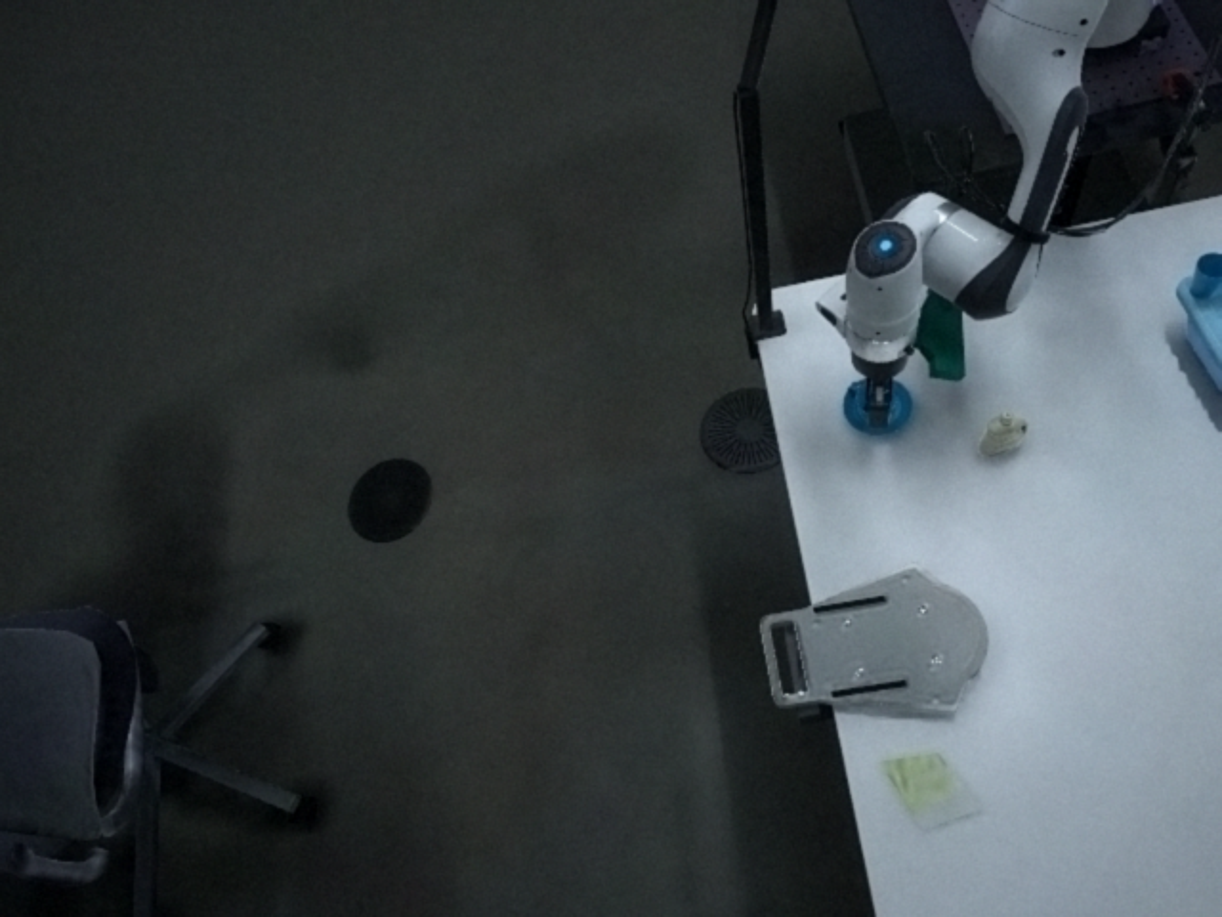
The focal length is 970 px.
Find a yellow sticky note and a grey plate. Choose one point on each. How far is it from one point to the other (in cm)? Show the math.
Yellow sticky note: pixel (919, 786), depth ≈ 118.1 cm
Grey plate: pixel (917, 635), depth ≈ 124.4 cm
Offset across the image ≈ 17.3 cm
Depth offset = 124.4 - 118.1 = 6.3 cm
Straight-line distance = √(offset across the image² + depth offset²) = √(17.3² + 6.3²) = 18.4 cm
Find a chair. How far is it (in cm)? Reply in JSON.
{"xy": [88, 732], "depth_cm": 168.0}
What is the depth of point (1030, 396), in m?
1.379
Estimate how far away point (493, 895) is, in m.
1.861
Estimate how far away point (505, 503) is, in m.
2.242
